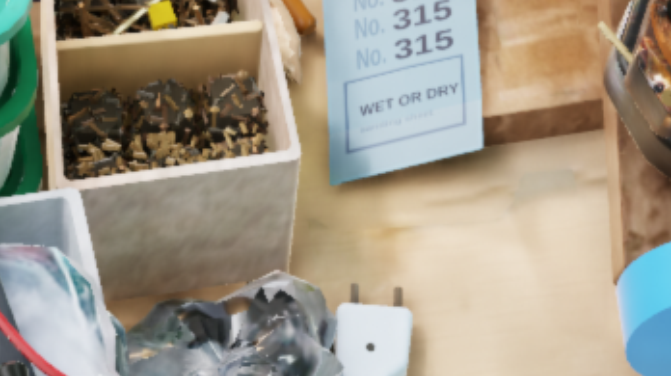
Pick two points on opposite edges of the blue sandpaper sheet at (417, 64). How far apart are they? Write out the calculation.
Actual size ≈ 6.9 cm
Edges: (326, 69), (479, 61)
Apparent size = sqrt((479 - 326)^2 + (69 - 61)^2) = 153 px
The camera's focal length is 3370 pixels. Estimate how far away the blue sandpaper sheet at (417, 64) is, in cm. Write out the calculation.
Distance = focal length * actual size / apparent size = 3370 * 6.9 / 153 = 152.0 cm
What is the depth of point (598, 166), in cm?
144.8
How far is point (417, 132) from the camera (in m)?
1.431
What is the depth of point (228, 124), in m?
1.379
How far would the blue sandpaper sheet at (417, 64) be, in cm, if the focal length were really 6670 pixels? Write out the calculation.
Distance = focal length * actual size / apparent size = 6670 * 6.9 / 153 = 300.8 cm
